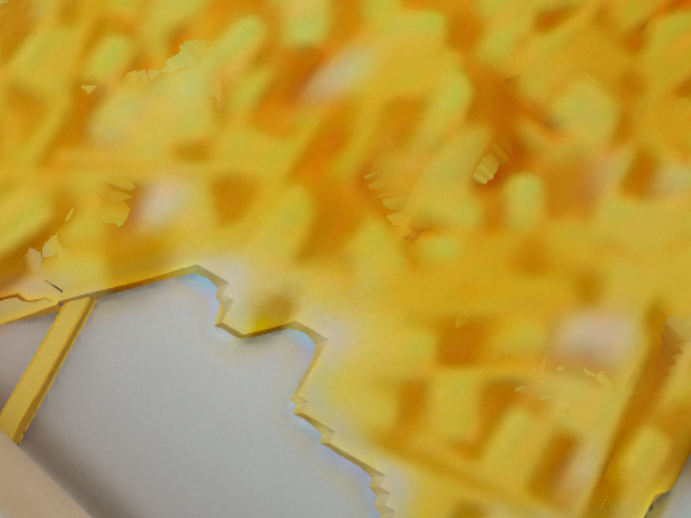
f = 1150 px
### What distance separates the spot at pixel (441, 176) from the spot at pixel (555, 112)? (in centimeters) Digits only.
1.7

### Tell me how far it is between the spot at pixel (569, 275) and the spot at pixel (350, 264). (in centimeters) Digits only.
2.8

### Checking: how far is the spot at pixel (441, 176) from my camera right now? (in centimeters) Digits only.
14.7

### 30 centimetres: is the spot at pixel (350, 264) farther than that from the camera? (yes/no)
no

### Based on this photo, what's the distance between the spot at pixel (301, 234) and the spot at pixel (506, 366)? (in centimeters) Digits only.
3.1

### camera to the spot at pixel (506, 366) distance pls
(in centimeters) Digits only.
14.5

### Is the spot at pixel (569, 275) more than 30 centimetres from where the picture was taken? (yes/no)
no

